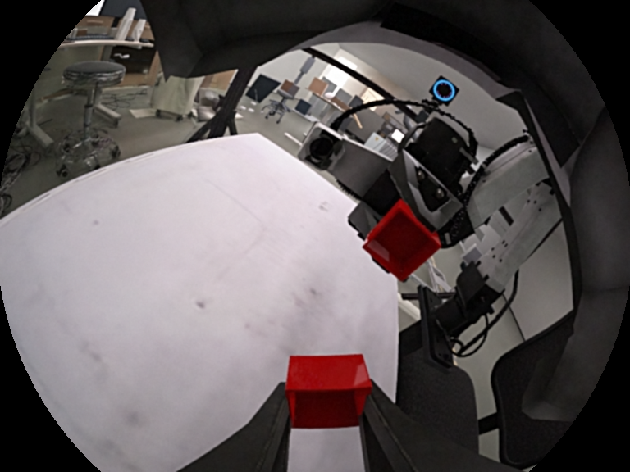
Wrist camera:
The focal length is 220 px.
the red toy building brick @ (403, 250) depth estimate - 127 mm
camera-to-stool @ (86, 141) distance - 626 mm
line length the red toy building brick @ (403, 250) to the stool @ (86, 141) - 1453 mm
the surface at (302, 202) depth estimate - 431 mm
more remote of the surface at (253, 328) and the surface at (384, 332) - the surface at (384, 332)
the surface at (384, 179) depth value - 175 mm
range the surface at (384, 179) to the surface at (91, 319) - 277 mm
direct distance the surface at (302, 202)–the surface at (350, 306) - 226 mm
